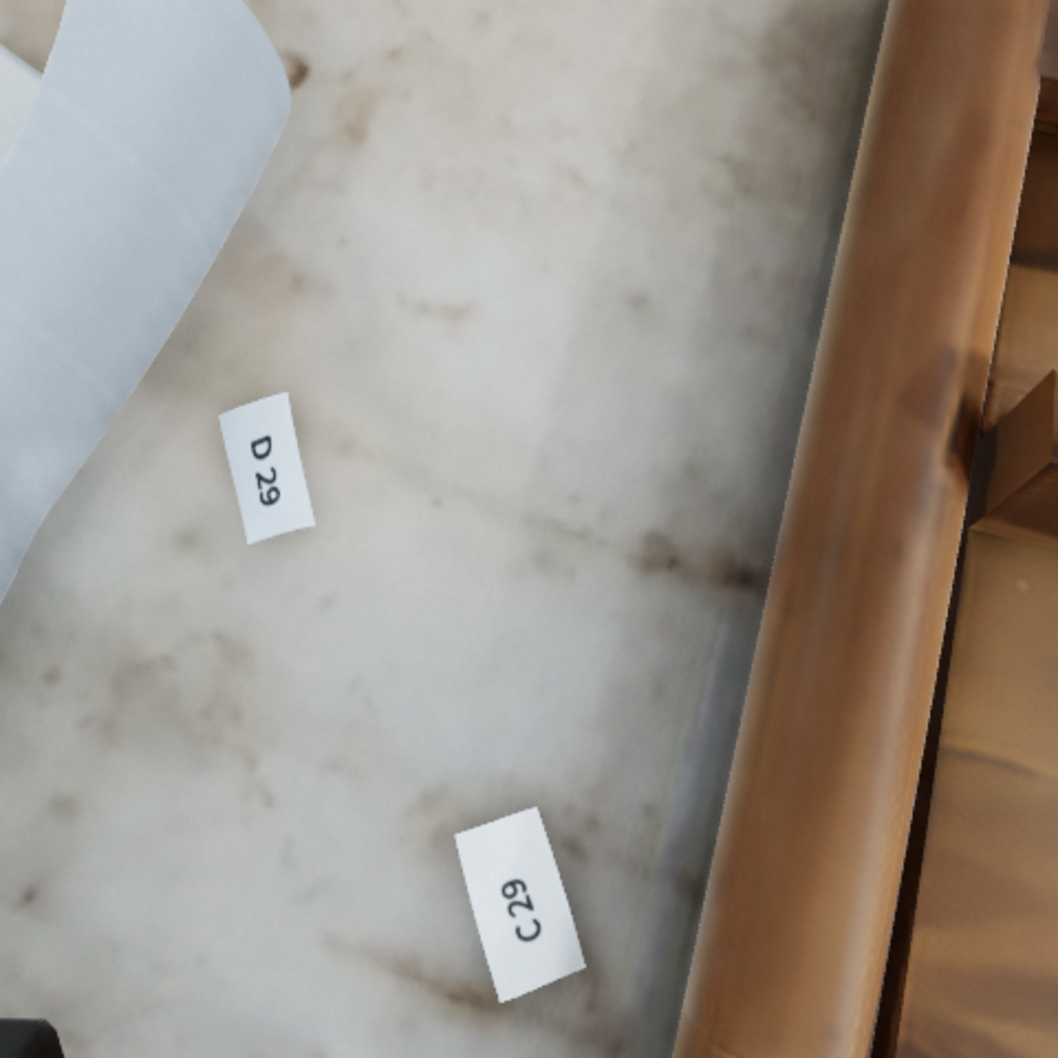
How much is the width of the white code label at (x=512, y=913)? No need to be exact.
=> Approximately 0.02 m.
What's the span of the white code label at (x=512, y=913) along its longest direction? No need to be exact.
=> Roughly 0.04 m.
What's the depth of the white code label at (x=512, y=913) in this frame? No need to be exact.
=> I'd estimate 0.22 m.
